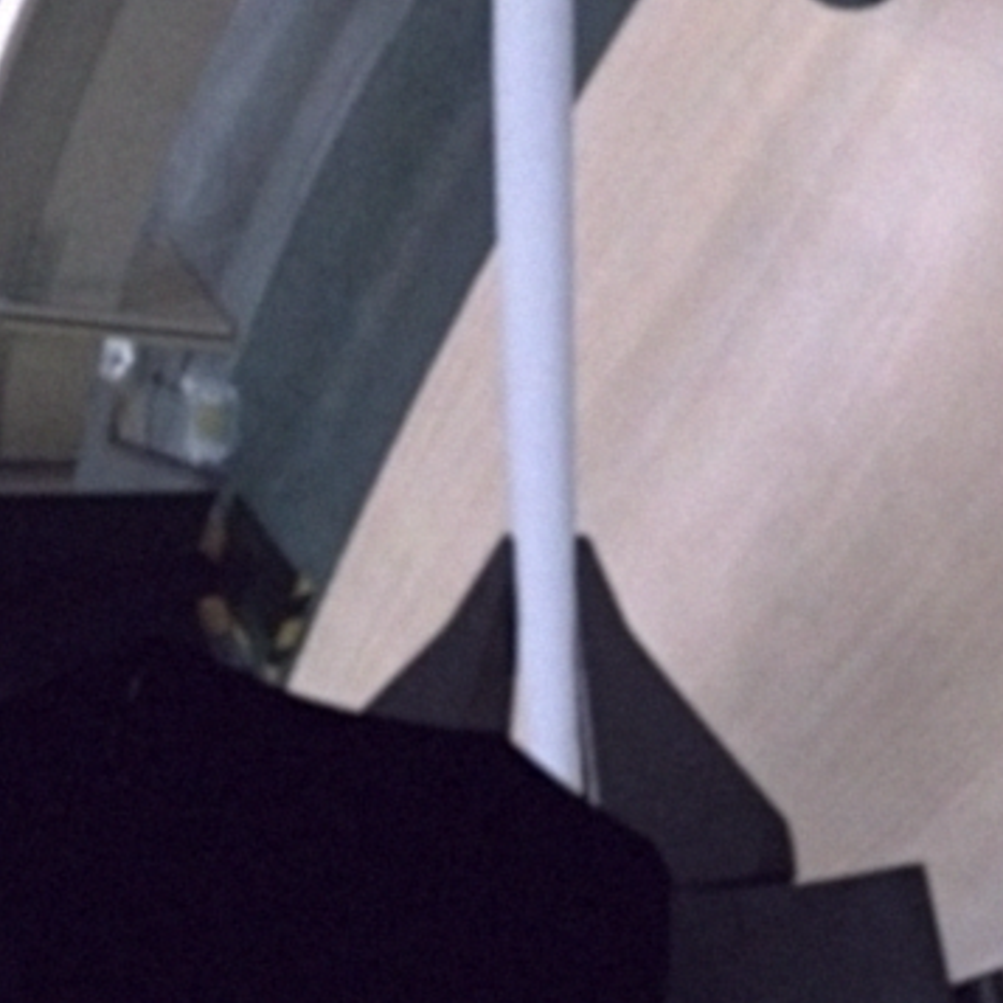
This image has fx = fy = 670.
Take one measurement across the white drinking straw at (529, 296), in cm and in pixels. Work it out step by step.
Physical size ≈ 1.1 cm
Endpoints: (500, 296), (572, 296)
Size in the image = 572 - 500 = 72 px
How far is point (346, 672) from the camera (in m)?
0.366
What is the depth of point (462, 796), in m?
0.016
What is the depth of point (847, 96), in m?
0.229
